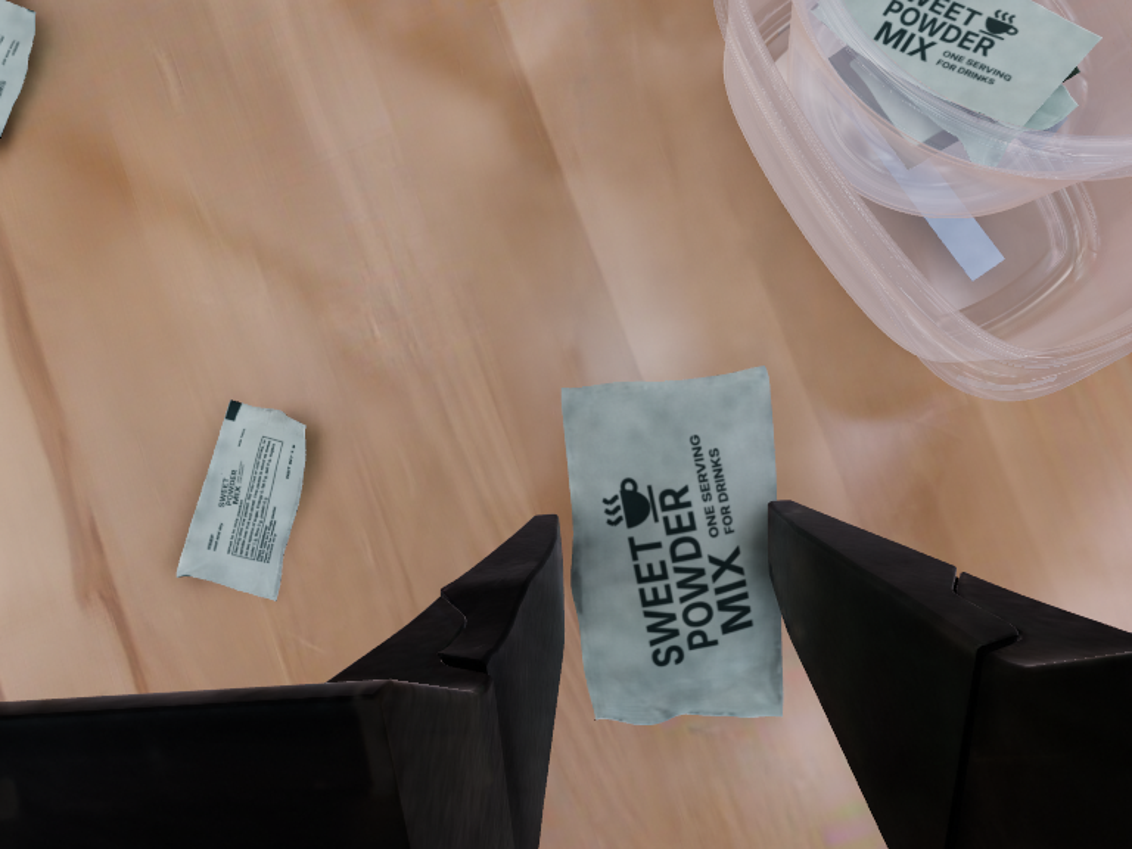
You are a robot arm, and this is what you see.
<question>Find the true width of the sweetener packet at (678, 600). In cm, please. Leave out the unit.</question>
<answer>3.2</answer>
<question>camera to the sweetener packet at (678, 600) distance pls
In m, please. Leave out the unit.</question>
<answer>0.103</answer>
